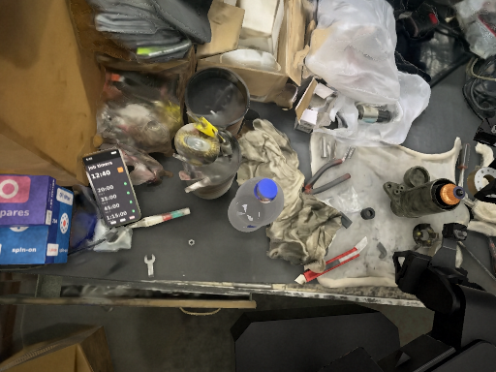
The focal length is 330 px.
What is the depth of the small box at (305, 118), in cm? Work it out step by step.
Physical size ≈ 5.6 cm
Opposite edges: (302, 132), (308, 109)
Size in the image = √((308 − 302)² + (132 − 109)²) = 24 px
Depth = focal length × physical size / size in the image = 330 × 5.6 / 24 = 77.0 cm
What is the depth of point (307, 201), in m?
0.688
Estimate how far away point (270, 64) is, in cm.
66.0
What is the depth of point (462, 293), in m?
0.466
